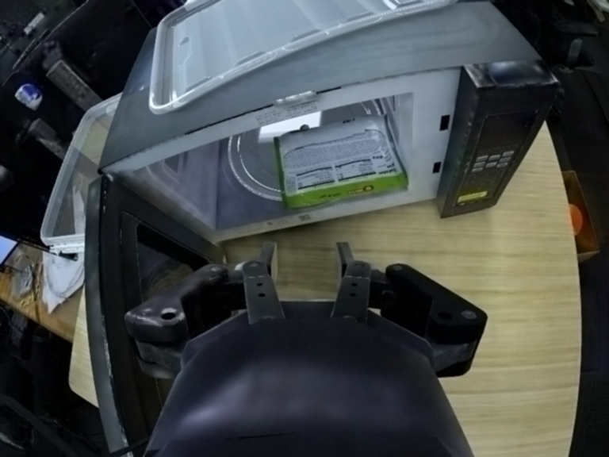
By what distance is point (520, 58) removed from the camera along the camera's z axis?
0.594ft

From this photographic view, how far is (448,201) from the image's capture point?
1.132 ft

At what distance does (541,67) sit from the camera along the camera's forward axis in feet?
0.564

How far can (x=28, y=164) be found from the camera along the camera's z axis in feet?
1.650

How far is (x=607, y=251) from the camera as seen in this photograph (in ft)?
3.138

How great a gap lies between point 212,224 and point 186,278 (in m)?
0.315

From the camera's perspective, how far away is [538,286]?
1.096ft

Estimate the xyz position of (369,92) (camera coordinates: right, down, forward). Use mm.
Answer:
(51, -107, 224)

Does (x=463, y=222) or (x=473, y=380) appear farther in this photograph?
(x=463, y=222)

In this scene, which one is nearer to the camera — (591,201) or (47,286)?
(47,286)

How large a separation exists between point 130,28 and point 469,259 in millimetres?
994

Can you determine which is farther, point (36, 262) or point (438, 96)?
point (36, 262)

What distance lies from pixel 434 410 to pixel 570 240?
470mm

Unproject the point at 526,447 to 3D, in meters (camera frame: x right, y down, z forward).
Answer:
(0.290, 0.287, 0.260)

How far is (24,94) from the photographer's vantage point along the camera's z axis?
1.884 ft

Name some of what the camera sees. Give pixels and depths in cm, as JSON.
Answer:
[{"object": "green white food packet", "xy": [348, 161], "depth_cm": 37.9}]

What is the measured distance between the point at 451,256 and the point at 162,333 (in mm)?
381

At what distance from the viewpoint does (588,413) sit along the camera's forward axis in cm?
74.8
